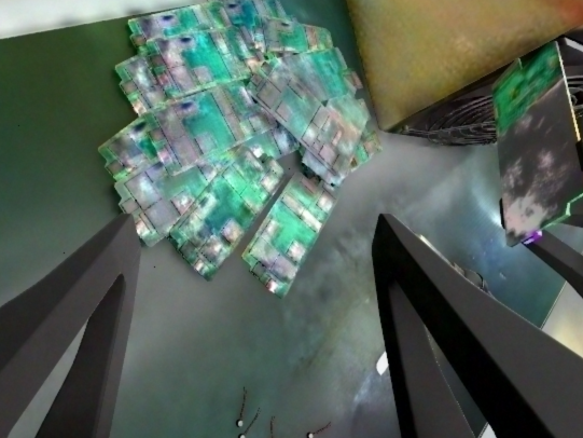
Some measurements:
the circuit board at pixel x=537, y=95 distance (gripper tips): 6 inches
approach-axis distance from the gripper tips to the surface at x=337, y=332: 3 inches
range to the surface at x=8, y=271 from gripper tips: 6 inches
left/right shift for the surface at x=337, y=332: Right 2 inches
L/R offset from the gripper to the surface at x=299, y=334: Right 1 inch
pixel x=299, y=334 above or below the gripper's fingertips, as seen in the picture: Below
